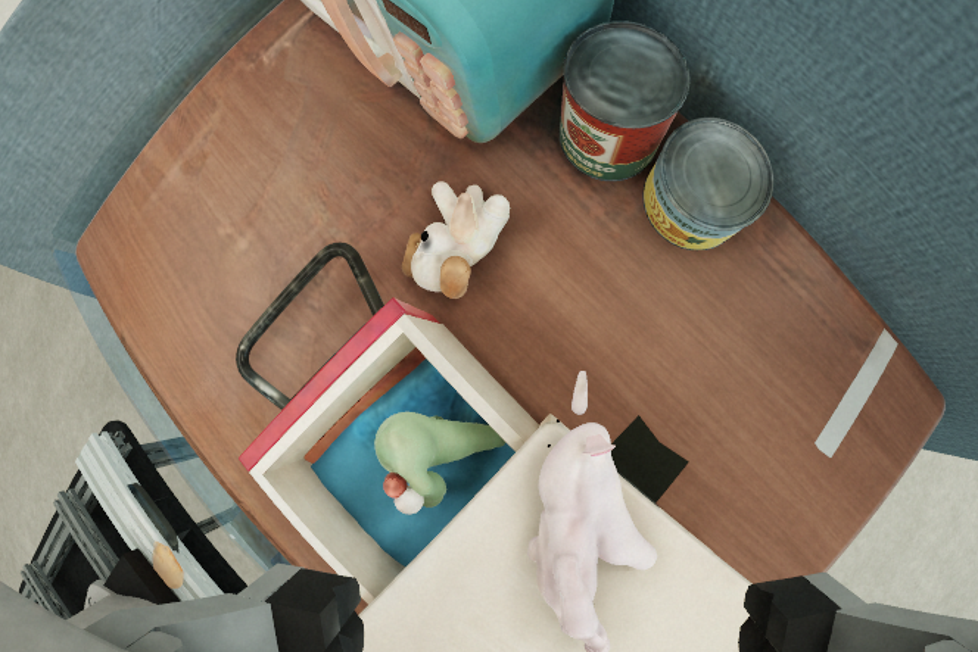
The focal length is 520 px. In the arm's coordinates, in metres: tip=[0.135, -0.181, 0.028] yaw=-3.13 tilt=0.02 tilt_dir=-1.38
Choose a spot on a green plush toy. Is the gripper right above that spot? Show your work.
Green plush toy: pixel (429, 442)
Spot straight below the gripper: (549, 489)
Gap right in the picture ≈ -0.052 m
Gap up in the picture ≈ 0.009 m
Picture right, in the arm's axes = (cos(yaw), sin(yaw)) = (cos(-3.13), sin(-3.13)) = (-1.000, -0.012)
Picture up, in the arm's axes = (-sin(yaw), cos(yaw)) = (0.012, -1.000)
Move = gap right * picture right + gap up * picture up = -0.052 * (-1.000, -0.012) + 0.009 * (0.012, -1.000) = (0.052, -0.008) m
Target = tip + move = (0.135, -0.181) + (0.052, -0.008) = (0.187, -0.189) m
Length of the move = sqrt(0.052^2 + (-0.008)^2) = 0.053 m
Lined up (within 0.02 m)? 0.053 >= 0.02, so no
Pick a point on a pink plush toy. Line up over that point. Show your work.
Pink plush toy: pixel (567, 573)
Spot straight below the gripper: (549, 489)
Gap right in the picture ≈ 0.007 m
Gap up in the picture ≈ -0.029 m
Picture right, in the arm's axes = (cos(yaw), sin(yaw)) = (cos(-3.13), sin(-3.13)) = (-1.000, -0.012)
Picture up, in the arm's axes = (-sin(yaw), cos(yaw)) = (0.012, -1.000)
Move = gap right * picture right + gap up * picture up = 0.007 * (-1.000, -0.012) + (-0.029) * (0.012, -1.000) = (-0.007, 0.029) m
Target = tip + move = (0.135, -0.181) + (-0.007, 0.029) = (0.128, -0.152) m
Length of the move = sqrt((-0.007)^2 + 0.029^2) = 0.030 m
Lined up already (within 0.02 m)? 0.030 >= 0.02, so no
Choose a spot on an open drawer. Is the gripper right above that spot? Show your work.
Open drawer: pixel (324, 514)
Spot straight below the gripper: (549, 489)
Gap right in the picture ≈ -0.112 m
Gap up in the picture ≈ -0.038 m
Picture right, in the arm's axes = (cos(yaw), sin(yaw)) = (cos(-3.13), sin(-3.13)) = (-1.000, -0.012)
Picture up, in the arm's axes = (-sin(yaw), cos(yaw)) = (0.012, -1.000)
Move = gap right * picture right + gap up * picture up = -0.112 * (-1.000, -0.012) + (-0.038) * (0.012, -1.000) = (0.112, 0.039) m
Target = tip + move = (0.135, -0.181) + (0.112, 0.039) = (0.247, -0.142) m
Length of the move = sqrt(0.112^2 + 0.039^2) = 0.119 m
Lined up (within 0.02 m)? 0.119 >= 0.02, so no
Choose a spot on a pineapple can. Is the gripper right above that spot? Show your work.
Pineapple can: pixel (694, 174)
Spot straight below the gripper: (549, 489)
Gap right in the picture ≈ 0.073 m
Gap up in the picture ≈ 0.144 m
Picture right, in the arm's axes = (cos(yaw), sin(yaw)) = (cos(-3.13), sin(-3.13)) = (-1.000, -0.012)
Picture up, in the arm's axes = (-sin(yaw), cos(yaw)) = (0.012, -1.000)
Move = gap right * picture right + gap up * picture up = 0.073 * (-1.000, -0.012) + 0.144 * (0.012, -1.000) = (-0.071, -0.145) m
Target = tip + move = (0.135, -0.181) + (-0.071, -0.145) = (0.064, -0.326) m
Length of the move = sqrt((-0.071)^2 + (-0.145)^2) = 0.161 m
Lined up (within 0.02 m)? 0.161 >= 0.02, so no
